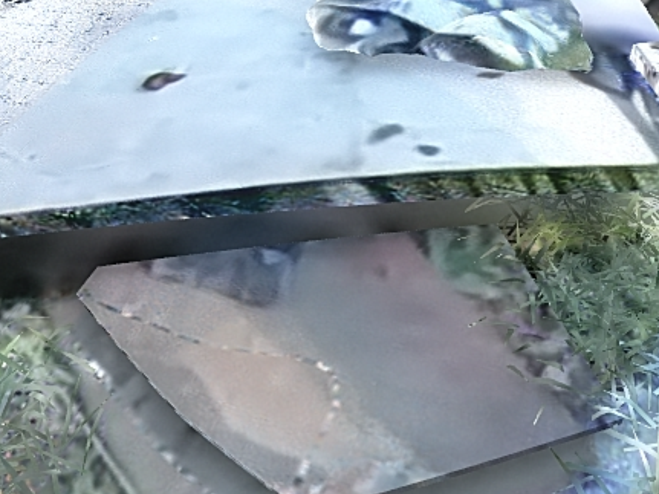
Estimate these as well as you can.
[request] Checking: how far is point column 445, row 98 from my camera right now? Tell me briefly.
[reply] Approximately 304 millimetres.
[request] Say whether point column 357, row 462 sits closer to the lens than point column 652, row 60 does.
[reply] yes
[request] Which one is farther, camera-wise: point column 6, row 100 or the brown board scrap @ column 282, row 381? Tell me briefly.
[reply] The farther one is point column 6, row 100.
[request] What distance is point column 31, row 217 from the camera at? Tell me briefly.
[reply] Close to 281 millimetres.
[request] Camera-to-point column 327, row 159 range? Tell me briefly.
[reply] About 281 millimetres.
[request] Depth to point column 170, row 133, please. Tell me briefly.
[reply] Close to 306 millimetres.
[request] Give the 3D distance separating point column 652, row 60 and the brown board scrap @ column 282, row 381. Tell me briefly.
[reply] 218 millimetres or so.
